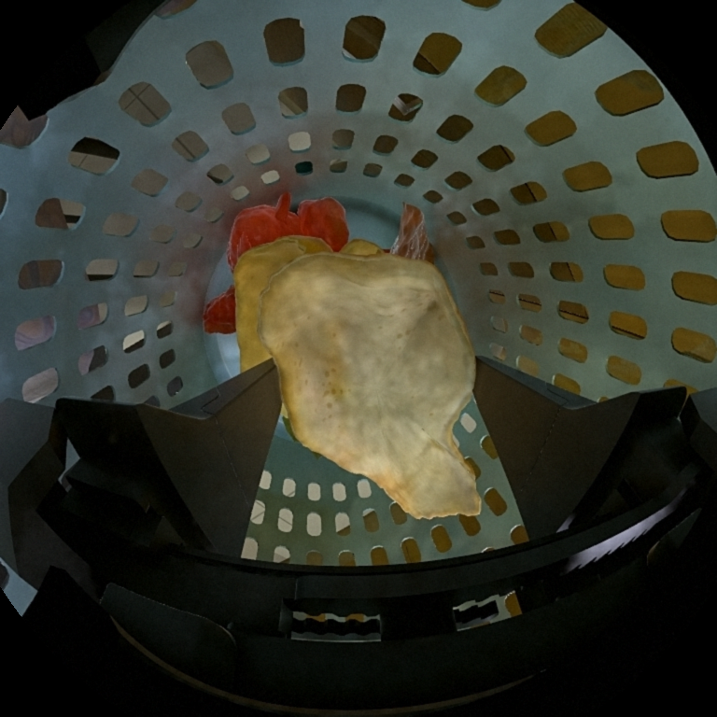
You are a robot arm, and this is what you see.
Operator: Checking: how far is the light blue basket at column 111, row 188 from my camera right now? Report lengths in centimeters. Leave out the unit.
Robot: 6
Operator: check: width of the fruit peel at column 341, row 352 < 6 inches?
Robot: yes
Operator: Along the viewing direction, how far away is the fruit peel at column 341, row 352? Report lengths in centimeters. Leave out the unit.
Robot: 11
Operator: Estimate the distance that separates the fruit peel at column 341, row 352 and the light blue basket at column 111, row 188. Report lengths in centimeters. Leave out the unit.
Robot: 10
